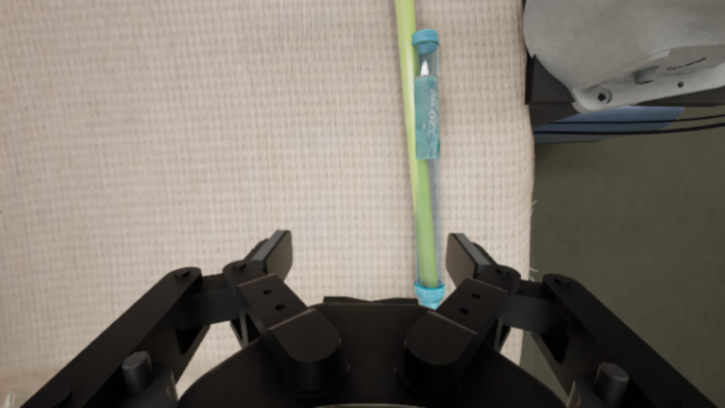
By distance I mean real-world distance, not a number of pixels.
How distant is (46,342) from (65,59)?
0.33m

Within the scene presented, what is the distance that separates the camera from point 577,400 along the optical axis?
6.5 centimetres

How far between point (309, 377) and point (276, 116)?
29.2 cm

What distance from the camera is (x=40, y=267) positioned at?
320mm

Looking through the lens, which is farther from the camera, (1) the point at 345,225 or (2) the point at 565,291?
(1) the point at 345,225

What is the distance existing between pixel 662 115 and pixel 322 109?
81.1cm

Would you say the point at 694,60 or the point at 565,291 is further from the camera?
the point at 694,60

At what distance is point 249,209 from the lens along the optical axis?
310 millimetres

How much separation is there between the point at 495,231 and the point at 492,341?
0.25 m

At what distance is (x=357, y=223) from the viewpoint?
0.31m

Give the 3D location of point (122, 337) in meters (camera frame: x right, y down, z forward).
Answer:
(-0.062, 0.034, 0.070)

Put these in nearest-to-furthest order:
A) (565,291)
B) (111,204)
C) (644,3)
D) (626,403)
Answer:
1. (626,403)
2. (565,291)
3. (644,3)
4. (111,204)

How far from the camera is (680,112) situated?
0.62 m

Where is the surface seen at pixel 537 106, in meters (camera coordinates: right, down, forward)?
(0.229, -0.128, 0.355)

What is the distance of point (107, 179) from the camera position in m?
0.31

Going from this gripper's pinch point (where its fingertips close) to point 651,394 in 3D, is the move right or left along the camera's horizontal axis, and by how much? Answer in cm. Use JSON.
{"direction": "right", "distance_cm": 5.6}

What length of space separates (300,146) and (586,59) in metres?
0.29

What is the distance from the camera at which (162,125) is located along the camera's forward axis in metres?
0.30

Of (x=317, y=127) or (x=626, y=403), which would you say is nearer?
(x=626, y=403)

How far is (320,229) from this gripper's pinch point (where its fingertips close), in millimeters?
164

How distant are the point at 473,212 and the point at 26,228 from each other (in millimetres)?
516

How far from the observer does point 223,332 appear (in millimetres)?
323

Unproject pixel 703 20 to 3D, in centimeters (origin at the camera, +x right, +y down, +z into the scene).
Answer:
(23.4, -12.6, 18.6)

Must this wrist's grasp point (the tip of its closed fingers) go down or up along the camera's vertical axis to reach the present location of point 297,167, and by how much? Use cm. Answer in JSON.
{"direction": "up", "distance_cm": 6.3}

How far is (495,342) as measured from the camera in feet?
0.28

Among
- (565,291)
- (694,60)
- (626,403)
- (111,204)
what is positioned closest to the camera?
(626,403)

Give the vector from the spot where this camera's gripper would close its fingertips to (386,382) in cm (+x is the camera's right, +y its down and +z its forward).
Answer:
(0.1, 1.7, -9.6)
